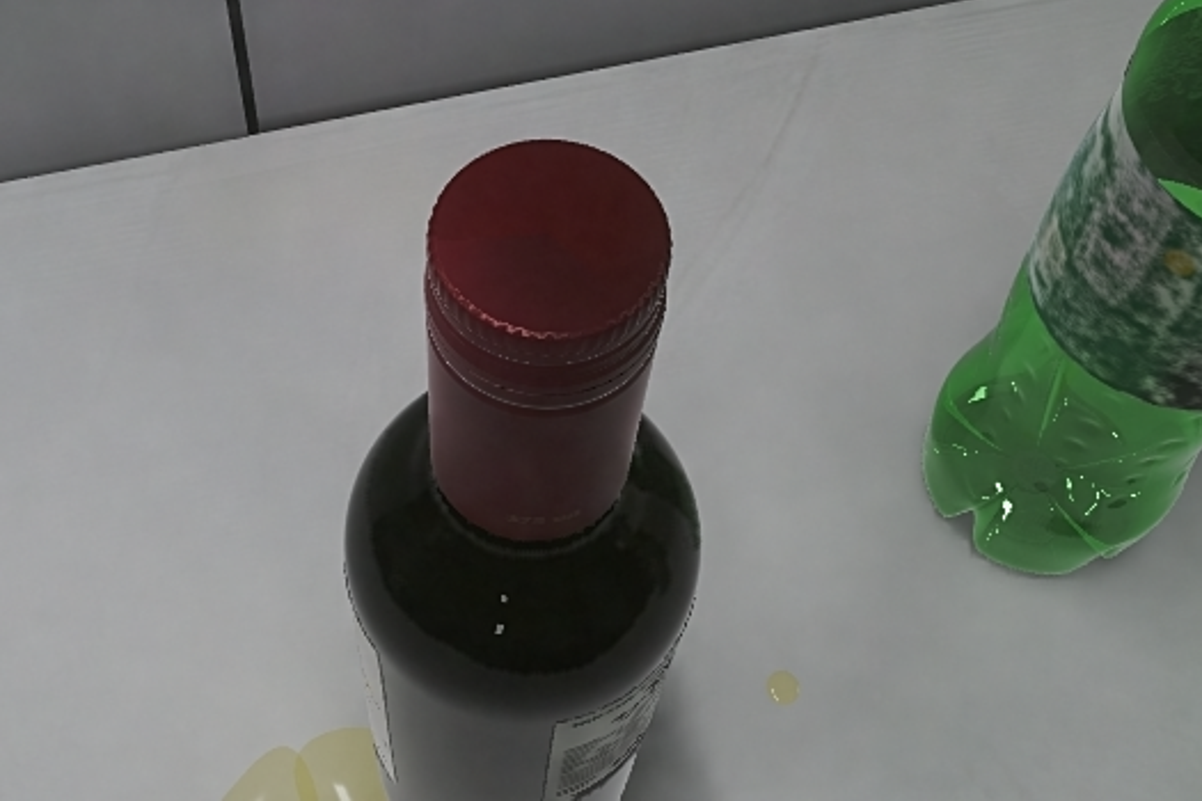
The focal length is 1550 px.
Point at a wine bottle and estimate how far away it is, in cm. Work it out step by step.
Pixel: (481, 657)
Opposite edges: (343, 556), (700, 556)
Apparent span = 700 − 343 = 357 px
Real span ≈ 5.8 cm
Distance from the camera = focal length × real span / apparent span = 1550 × 5.8 / 357 = 25.2 cm
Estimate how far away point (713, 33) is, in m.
0.50
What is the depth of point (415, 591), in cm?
24.2
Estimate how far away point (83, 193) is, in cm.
48.0
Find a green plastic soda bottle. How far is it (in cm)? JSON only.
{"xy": [1175, 184], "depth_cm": 28.1}
